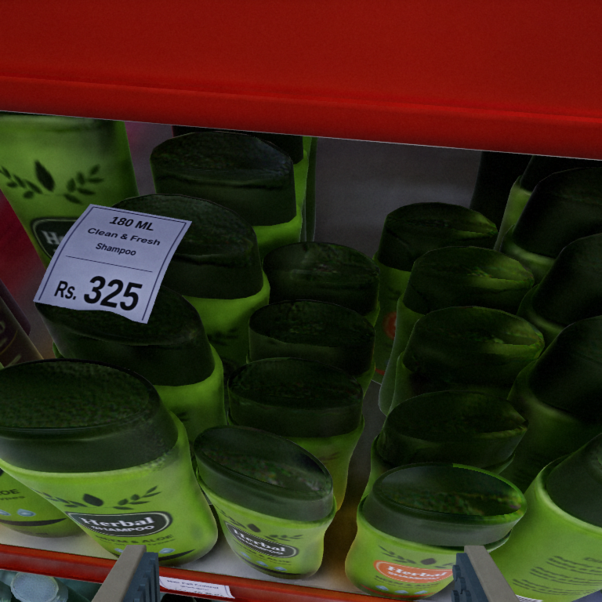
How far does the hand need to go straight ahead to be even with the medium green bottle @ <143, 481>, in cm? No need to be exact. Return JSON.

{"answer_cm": 7}

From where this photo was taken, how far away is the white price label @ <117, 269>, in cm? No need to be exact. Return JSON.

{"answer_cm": 21}

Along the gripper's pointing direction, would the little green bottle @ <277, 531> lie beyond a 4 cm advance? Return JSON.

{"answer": true}

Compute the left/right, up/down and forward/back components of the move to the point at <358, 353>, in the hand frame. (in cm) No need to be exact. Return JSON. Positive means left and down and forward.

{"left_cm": -2, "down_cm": -2, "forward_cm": 11}

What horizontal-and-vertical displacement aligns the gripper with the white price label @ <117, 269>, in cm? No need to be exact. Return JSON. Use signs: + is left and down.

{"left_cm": 6, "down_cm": -6}

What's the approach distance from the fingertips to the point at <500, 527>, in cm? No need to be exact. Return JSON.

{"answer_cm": 6}

